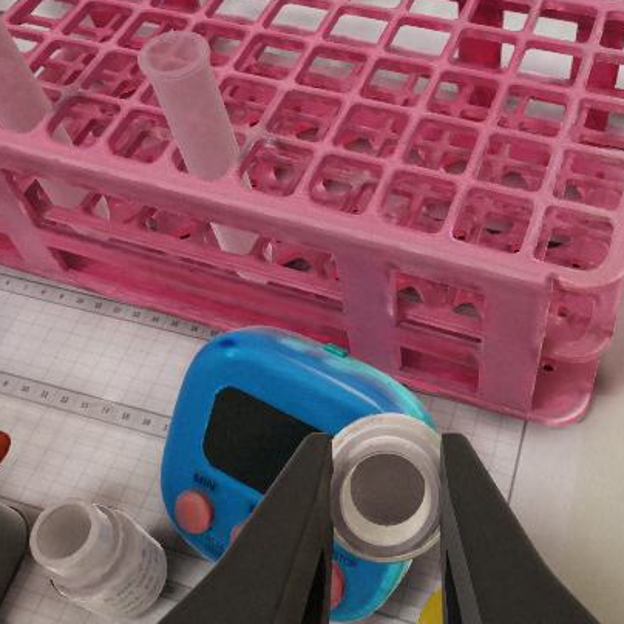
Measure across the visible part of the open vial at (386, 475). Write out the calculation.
True span ≈ 2.3 cm
Edge pixels: (386, 413), (386, 563)
Span in pixels = 563 - 413 = 150 px
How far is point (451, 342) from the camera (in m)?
0.211
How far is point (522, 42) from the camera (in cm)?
22.7
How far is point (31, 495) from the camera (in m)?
0.224
